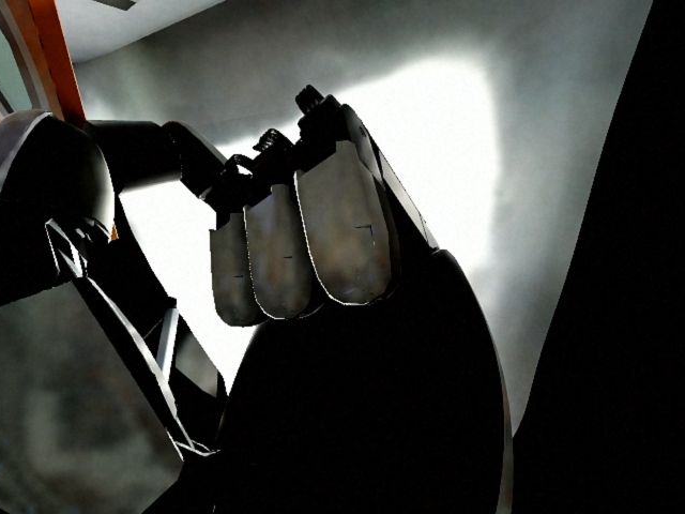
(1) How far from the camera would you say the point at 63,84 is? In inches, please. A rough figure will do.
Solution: 3 in
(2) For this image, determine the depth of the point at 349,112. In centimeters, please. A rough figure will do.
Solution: 6 cm
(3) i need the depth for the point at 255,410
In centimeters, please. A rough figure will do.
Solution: 8 cm
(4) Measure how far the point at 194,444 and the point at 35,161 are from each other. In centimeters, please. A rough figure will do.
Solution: 9 cm
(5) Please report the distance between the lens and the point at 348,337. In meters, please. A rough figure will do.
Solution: 0.07 m
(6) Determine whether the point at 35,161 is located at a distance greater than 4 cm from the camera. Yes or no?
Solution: Yes
